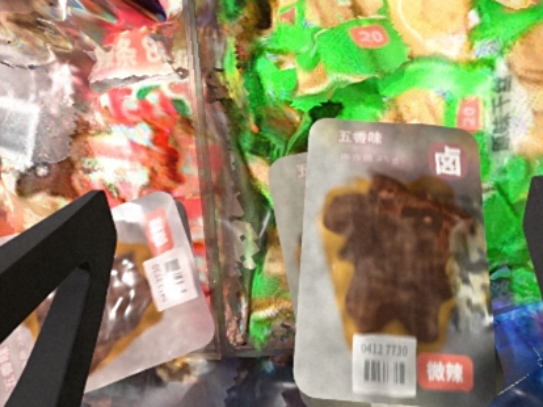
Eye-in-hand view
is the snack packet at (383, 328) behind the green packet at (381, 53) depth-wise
No.
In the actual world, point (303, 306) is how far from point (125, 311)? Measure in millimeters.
About 97 millimeters.
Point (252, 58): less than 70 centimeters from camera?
Yes.
